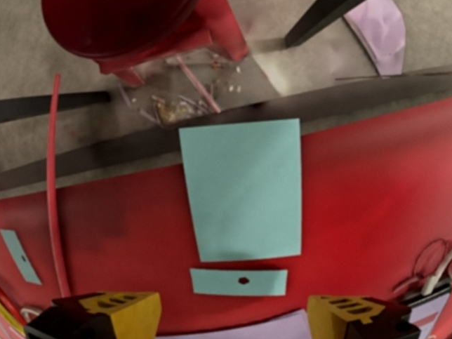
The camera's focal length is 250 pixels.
Please report the distance between the lens and the red stick at pixel column 62, row 281. -> It's about 14.7 centimeters away.
Where's the red stick at pixel column 62, row 281 relative to the claw, left or right? -> For the red stick at pixel column 62, row 281, it's left.
To get the tool pointing straight at the light blue paper card, which way do I go and by how much? -> That's 0.6 centimeters to the right and 7.8 centimeters up.
Compared with the jaws, is point column 269, row 295 on the left or the right? -> Right.
Current distance from fingertips to point column 84, row 191? -> About 11.9 centimeters straight-line.
Compute the up-down displacement of the red stick at pixel column 62, row 281 from the gripper's pointing axis in the gripper's own frame. -> Roughly 2.1 centimeters down.
